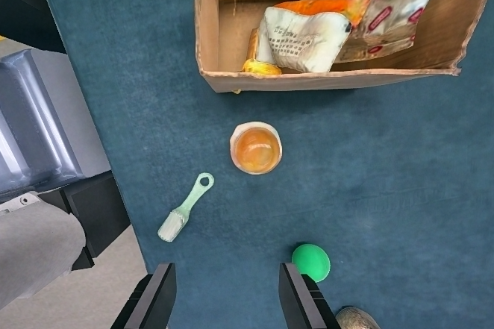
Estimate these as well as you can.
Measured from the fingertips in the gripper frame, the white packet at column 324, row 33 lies 0.106 meters right, 0.180 meters up and 0.164 meters forward.
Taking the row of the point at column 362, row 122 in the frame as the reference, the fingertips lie below it.
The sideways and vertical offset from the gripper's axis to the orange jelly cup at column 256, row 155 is 0.039 meters right and 0.037 meters up.
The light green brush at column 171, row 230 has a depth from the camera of 0.384 meters.
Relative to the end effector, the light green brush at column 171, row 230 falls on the left.
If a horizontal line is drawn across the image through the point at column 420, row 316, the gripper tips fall above it.
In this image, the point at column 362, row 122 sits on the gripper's right.
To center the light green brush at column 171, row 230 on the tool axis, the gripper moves 0.111 meters left and 0.112 meters down.
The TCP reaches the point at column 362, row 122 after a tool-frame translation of 0.220 meters right, 0.086 meters up and 0.259 meters forward.
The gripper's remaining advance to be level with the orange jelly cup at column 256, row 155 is 0.214 meters.
